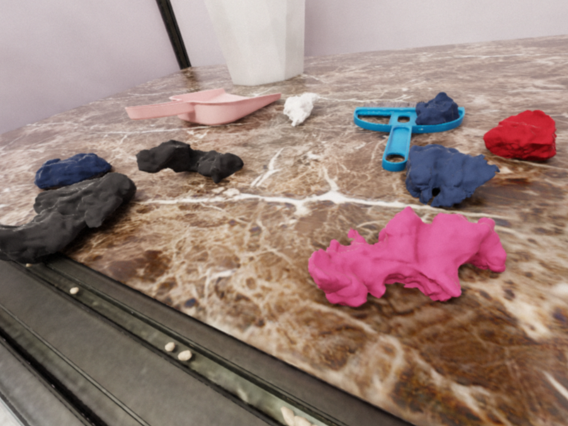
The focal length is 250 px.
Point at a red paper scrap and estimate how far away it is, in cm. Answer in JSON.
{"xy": [532, 138], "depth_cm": 17.6}
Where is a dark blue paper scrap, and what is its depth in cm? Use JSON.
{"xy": [437, 160], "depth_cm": 17.4}
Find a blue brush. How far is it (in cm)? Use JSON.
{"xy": [395, 129], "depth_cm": 24.9}
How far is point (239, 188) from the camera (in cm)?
21.6
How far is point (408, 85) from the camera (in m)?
0.369
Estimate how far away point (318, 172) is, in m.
0.217
